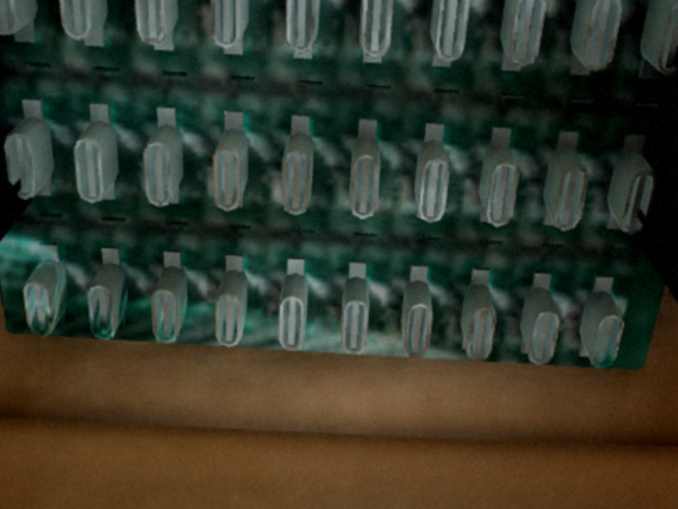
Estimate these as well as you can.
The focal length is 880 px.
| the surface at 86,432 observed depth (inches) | 5 |
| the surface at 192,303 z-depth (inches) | 4 |
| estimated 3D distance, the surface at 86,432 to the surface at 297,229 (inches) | 2 |
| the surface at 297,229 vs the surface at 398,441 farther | surface at 398,441 |
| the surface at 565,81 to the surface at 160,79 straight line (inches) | 2 |
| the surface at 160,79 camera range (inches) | 4 |
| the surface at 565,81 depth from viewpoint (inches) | 4 |
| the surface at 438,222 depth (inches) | 4 |
